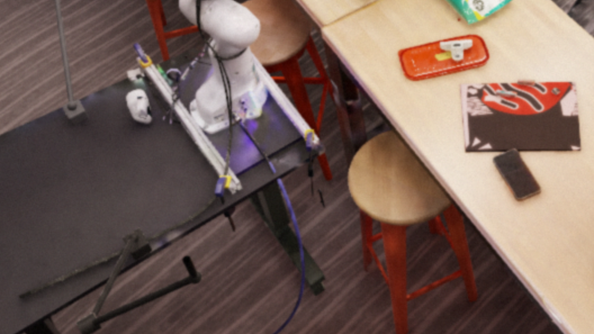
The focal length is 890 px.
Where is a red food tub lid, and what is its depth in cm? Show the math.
Pixel: (417, 65)
Edges: (400, 67), (486, 47)
Apparent size = √((486 - 400)² + (67 - 47)²) = 88 px
True size ≈ 24.3 cm
Distance = focal length × true size / apparent size = 890 × 24.3 / 88 = 245.8 cm
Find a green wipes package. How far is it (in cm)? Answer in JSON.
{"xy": [474, 6], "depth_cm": 250.1}
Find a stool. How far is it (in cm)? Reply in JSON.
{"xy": [408, 188], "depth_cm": 251.0}
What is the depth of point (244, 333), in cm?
294.3
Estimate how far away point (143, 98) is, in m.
2.532
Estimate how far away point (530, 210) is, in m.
2.086
